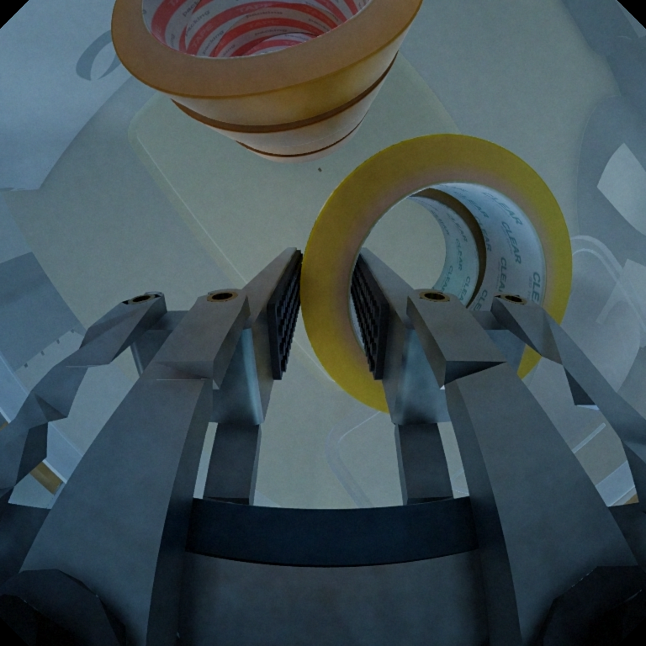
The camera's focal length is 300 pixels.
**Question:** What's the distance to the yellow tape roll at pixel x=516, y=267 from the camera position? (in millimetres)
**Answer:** I'd say 121 mm.

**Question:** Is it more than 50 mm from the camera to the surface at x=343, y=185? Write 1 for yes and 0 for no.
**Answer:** 1

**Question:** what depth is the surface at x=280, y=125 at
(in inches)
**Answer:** I'd estimate 3.7 in.

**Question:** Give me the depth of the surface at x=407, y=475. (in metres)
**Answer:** 0.048 m or so.

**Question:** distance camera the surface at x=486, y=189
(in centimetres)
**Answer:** 9.1 cm or so.

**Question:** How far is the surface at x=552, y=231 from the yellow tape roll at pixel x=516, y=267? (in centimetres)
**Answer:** About 3.1 cm, straight-line.

